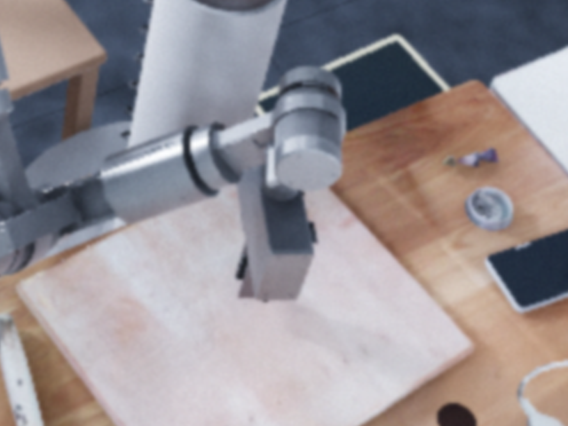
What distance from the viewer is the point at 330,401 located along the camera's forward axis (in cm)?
155.6

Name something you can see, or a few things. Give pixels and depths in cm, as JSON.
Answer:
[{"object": "black smartphone", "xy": [530, 271], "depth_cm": 171.4}]

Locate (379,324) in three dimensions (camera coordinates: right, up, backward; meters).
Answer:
(0.104, -0.122, -1.626)

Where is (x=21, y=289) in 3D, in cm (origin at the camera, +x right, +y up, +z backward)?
(-28.3, -8.3, -156.1)

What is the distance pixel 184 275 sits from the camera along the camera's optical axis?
5.290 ft

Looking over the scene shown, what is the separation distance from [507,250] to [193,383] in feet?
1.392

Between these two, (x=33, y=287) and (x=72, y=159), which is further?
(x=72, y=159)

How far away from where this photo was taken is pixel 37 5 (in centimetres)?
222.6

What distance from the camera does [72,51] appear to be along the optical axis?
2184 millimetres

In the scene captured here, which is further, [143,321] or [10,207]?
[143,321]

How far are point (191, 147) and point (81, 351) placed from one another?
311mm

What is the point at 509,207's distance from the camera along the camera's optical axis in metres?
1.771

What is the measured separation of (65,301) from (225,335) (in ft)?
0.580

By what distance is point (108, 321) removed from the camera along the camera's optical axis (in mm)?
1559

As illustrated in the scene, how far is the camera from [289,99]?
1297 millimetres

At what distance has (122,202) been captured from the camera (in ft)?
4.482

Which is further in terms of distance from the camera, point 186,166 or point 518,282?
point 518,282

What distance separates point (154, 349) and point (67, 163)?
78.1 cm
